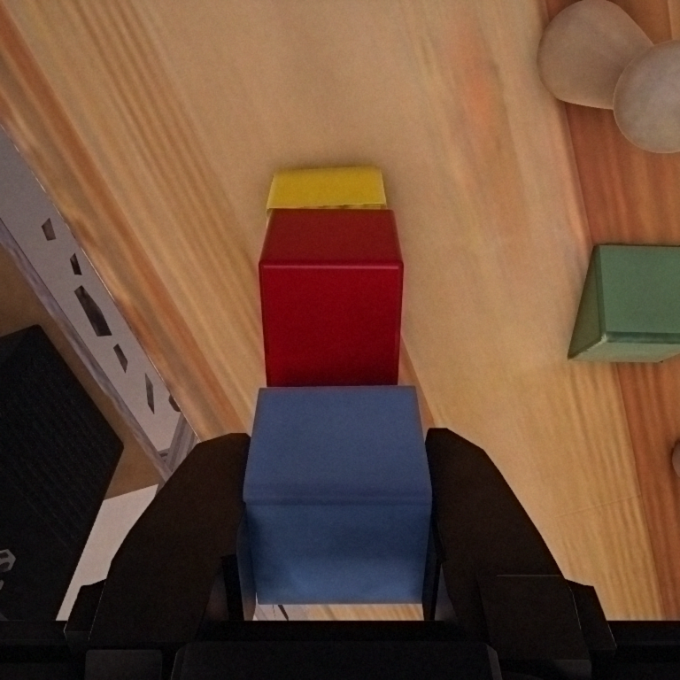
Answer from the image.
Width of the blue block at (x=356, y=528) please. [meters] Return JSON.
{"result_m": 0.029}
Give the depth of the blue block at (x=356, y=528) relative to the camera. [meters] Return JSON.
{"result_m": 0.110}
